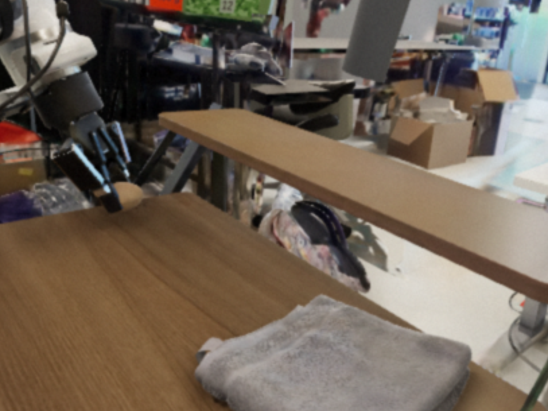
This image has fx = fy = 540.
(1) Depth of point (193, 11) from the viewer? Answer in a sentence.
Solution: Measured from the camera, point (193, 11) is 200.5 cm away.
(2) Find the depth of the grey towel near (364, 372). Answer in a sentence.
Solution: The grey towel near (364, 372) appears at a camera distance of 42.5 cm.
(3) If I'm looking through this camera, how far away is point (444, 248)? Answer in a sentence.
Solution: The estimated depth of point (444, 248) from the camera is 41.9 cm.
